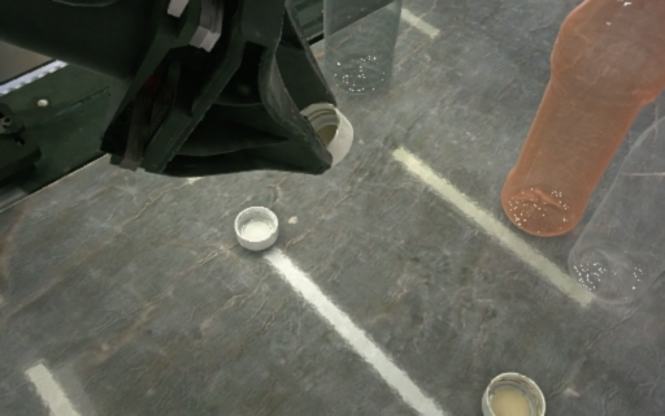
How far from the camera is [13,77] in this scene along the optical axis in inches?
21.86

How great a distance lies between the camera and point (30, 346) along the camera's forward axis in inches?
15.81

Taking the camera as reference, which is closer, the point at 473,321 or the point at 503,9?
the point at 473,321

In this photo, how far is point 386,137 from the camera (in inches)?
20.52

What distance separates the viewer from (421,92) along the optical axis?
1.821ft

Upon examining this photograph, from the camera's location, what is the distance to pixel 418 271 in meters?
0.443

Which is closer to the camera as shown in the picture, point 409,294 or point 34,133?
point 409,294

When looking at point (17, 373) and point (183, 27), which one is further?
point (17, 373)

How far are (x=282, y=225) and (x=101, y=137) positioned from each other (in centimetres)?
24.2

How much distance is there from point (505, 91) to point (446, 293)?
22.3 centimetres

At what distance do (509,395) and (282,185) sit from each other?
0.229 meters

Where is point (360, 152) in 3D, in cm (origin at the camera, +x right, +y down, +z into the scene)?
(2.3, -4.6, 51.0)

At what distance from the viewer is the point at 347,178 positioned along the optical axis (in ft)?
1.617

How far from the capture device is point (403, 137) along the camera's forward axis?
0.522 metres

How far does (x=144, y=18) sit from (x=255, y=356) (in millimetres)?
262

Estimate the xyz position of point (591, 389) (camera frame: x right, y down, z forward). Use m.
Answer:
(0.166, 0.116, 0.393)

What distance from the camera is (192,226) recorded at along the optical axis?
0.461 m
